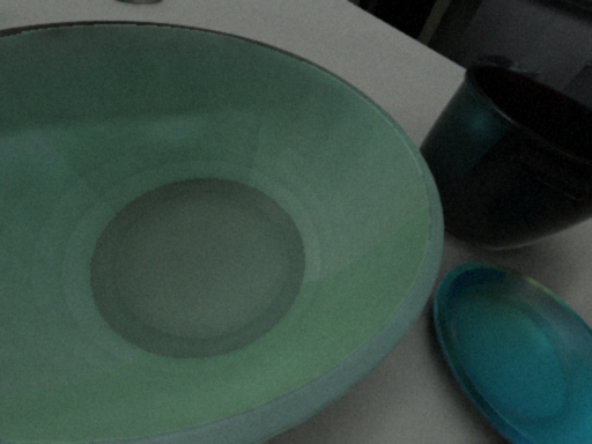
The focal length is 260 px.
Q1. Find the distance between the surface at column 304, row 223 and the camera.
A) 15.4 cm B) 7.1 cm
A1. A

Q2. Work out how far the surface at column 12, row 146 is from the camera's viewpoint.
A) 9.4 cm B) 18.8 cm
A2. A

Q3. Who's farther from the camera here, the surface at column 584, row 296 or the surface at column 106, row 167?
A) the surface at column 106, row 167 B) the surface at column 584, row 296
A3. B

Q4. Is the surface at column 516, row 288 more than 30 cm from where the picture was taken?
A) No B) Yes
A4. A

